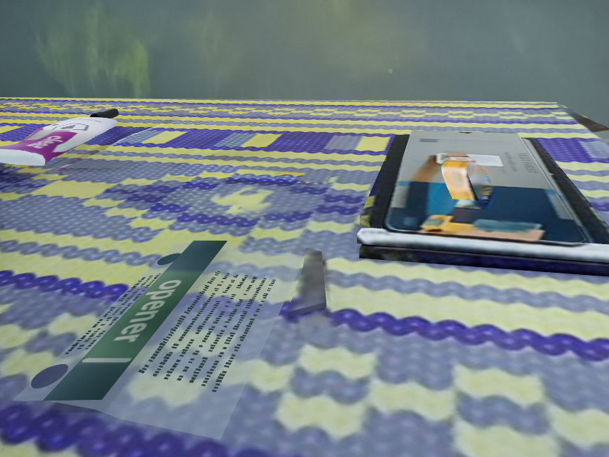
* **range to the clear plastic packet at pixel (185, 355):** 13 cm
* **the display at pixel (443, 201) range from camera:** 21 cm
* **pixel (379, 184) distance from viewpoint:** 24 cm
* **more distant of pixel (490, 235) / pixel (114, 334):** pixel (490, 235)
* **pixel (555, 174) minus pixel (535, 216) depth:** 5 cm
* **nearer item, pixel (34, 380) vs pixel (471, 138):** pixel (34, 380)
